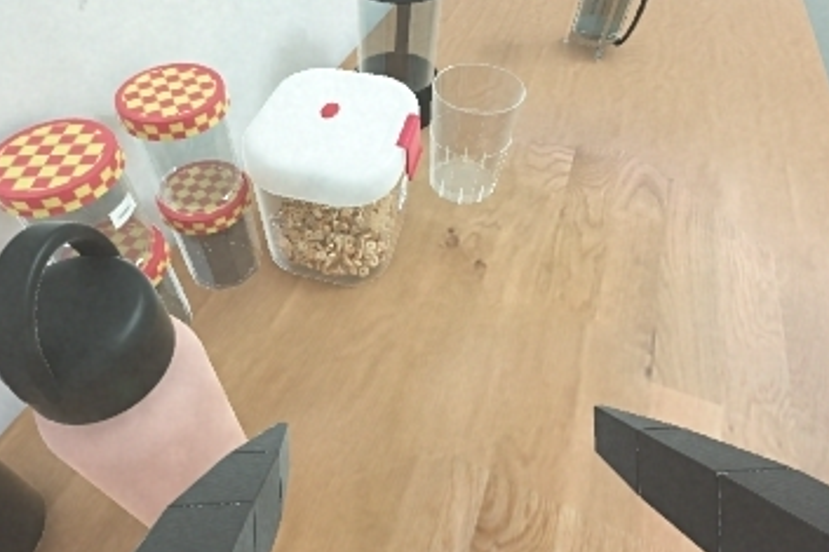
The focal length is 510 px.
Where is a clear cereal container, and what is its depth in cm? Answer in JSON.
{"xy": [313, 167], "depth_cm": 38.7}
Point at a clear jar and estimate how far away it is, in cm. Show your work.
Location: (182, 184)
Endpoints: (150, 179), (236, 159)
Apparent span = √((236 - 150)² + (179 - 159)²) = 88 px
Physical span ≈ 6.6 cm
Depth = focal length × physical span / apparent span = 510 × 6.6 / 88 = 38.2 cm
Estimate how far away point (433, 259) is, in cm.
51.0
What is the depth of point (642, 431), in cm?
12.0
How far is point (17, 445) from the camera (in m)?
0.391
